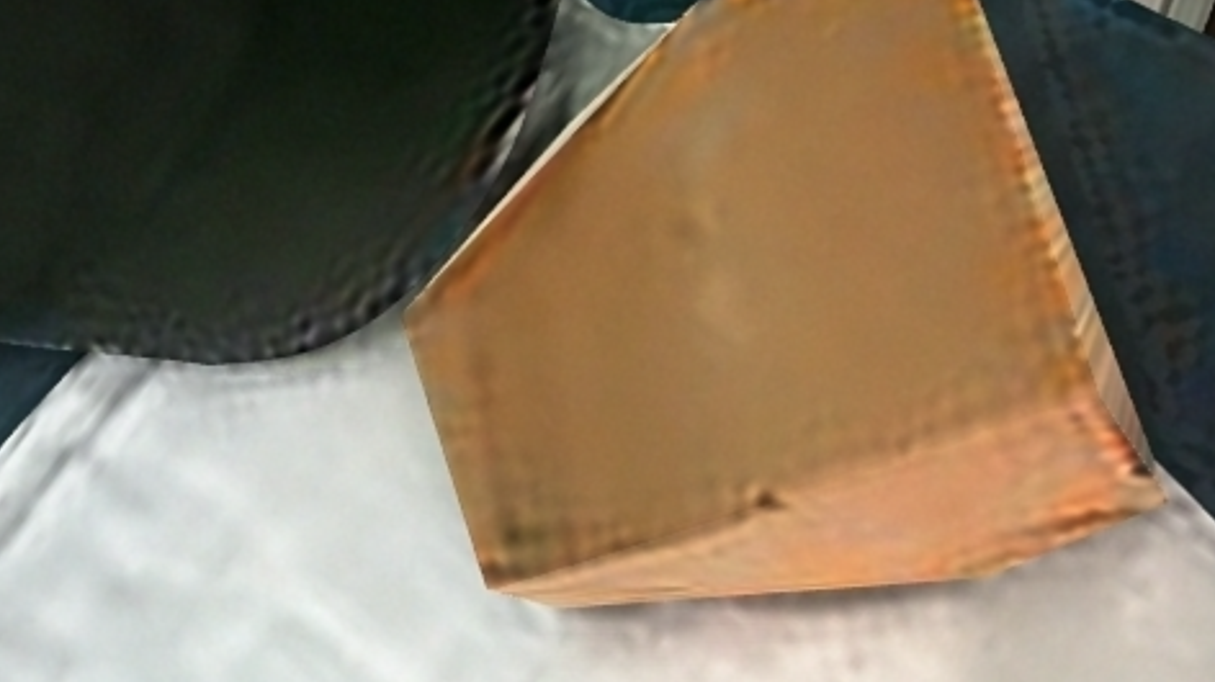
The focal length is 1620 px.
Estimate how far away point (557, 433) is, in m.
0.338
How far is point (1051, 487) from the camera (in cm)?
33.9
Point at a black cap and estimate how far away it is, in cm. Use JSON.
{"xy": [323, 60], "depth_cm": 42.5}
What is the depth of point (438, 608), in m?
0.382
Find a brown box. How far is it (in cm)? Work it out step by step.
Pixel: (889, 315)
Edge pixels: (440, 441), (1057, 206)
Span in the image = √((1057 - 440)² + (441 - 206)²) = 660 px
Actual span ≈ 13.8 cm
Distance = focal length × actual span / span in the image = 1620 × 13.8 / 660 = 33.9 cm
